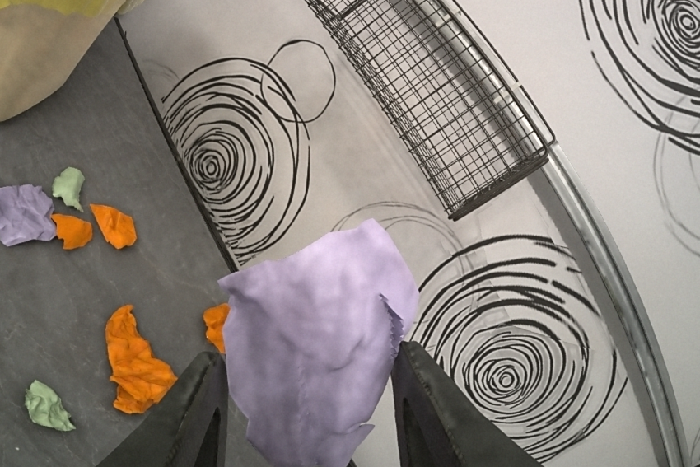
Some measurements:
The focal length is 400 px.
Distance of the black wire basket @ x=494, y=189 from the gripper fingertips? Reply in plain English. The black wire basket is 19.9 cm away.
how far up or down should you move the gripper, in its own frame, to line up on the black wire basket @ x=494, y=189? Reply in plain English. For the arm to point straight at the black wire basket @ x=494, y=189, its up/down shift in the gripper's frame is 2.6 cm down.
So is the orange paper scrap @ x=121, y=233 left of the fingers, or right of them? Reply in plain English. Left, as far as I can tell.
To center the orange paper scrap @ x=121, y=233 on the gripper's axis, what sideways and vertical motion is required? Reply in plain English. The gripper should go 19.3 cm left and 14.0 cm down.
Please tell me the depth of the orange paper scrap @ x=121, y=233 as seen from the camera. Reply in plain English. Its depth is about 39.8 cm.
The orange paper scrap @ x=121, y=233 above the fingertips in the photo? Yes.
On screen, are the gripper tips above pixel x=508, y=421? Yes.
